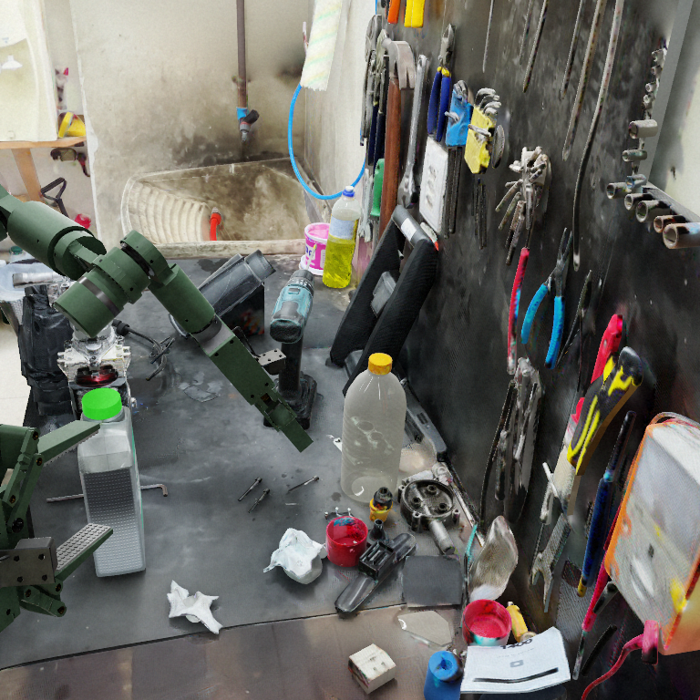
Operator: Can you tell how far point (225, 452) is from the camera? Roughly is fine. Say it as you would aloud.
Robot: One hundred sixteen centimetres
Operator: How far do you reckon point (222, 384) is from point (234, 193)? Roughly is fine. Say it as you would aloud.
Robot: One hundred three centimetres
Operator: Work out how far the white printed sheet at (510, 664) is from the camera's viewpoint. Roughly is fine. Say it as you would aloud.
Robot: Eighty-two centimetres
Operator: ok so the translucent bottle at (373, 406) and point (222, 384), which one is further away from the camera in this shot
Robot: Point (222, 384)
Operator: Is point (234, 193) nearer the camera than the wrench at (411, 192) is? (yes/no)
Robot: No
